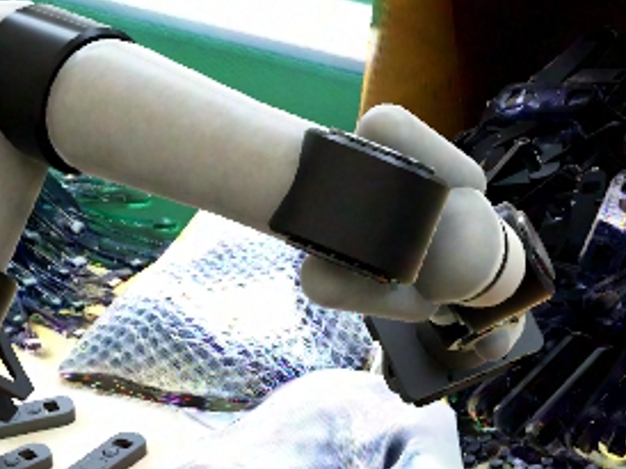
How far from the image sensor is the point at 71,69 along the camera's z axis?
10.910 ft

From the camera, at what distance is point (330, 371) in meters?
4.06

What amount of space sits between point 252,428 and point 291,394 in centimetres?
3.7

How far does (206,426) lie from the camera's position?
4.10m

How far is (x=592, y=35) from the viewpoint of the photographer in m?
4.27

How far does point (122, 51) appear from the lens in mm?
3328

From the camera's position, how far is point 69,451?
4104 mm

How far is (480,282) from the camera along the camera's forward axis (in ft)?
10.83

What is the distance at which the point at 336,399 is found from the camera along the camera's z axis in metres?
4.02

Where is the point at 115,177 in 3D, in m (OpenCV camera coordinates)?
(-0.112, -0.032, 3.321)

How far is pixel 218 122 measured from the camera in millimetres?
3269

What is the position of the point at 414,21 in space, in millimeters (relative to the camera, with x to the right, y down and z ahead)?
(75, -156, 4300)

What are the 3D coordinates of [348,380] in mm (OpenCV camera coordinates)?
(24, 101, 4038)
